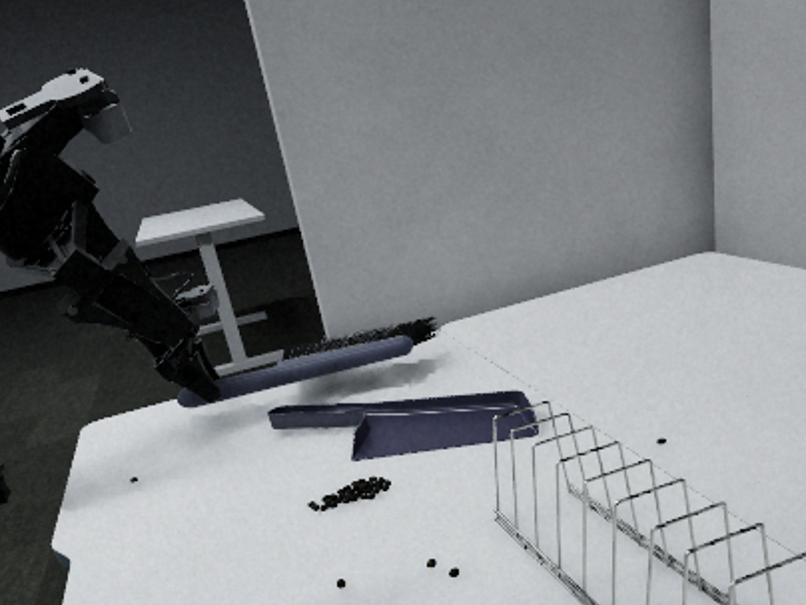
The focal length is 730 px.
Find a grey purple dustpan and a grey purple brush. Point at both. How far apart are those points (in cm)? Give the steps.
Grey purple dustpan: at (475, 424), depth ≈ 88.8 cm
Grey purple brush: at (308, 358), depth ≈ 104.9 cm
Offset in the image plane ≈ 25.3 cm
Depth offset = 104.9 − 88.8 = 16.1 cm
Total distance = √(offset in the image plane² + depth offset²) = √(25.3² + 16.1²) = 30.0 cm
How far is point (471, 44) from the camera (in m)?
1.180
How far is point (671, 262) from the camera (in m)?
1.441
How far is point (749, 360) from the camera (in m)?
0.937
